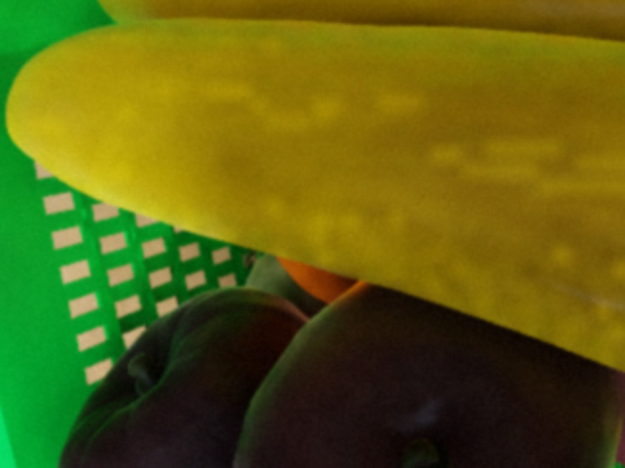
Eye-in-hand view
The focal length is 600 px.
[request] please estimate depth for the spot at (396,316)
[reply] 3.2 inches
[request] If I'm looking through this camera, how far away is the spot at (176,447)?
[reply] 4.4 inches
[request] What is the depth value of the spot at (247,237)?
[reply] 3.0 inches
